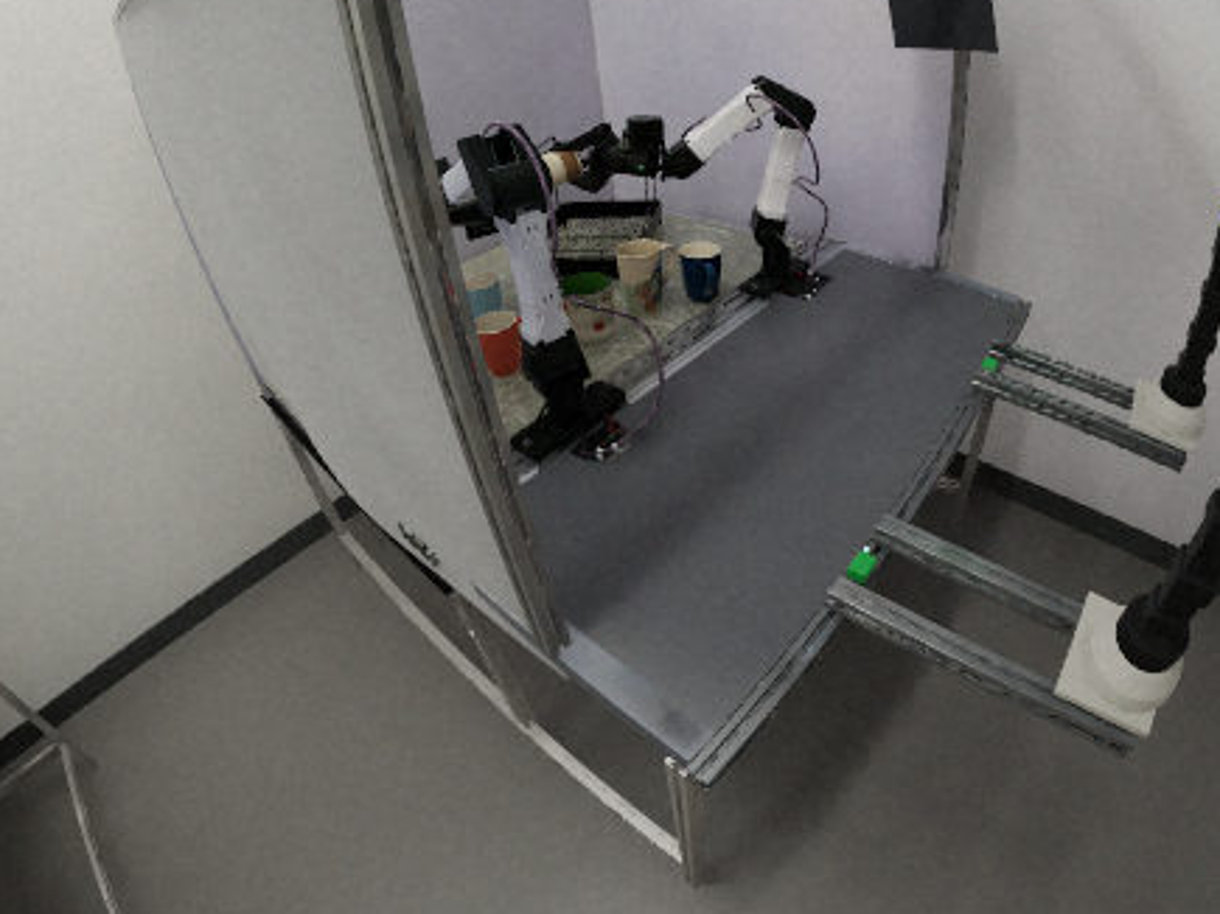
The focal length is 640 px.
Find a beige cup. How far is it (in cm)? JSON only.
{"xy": [638, 281], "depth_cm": 122.1}
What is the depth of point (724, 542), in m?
0.79
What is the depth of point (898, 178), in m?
1.30
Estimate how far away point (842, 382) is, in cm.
103.2
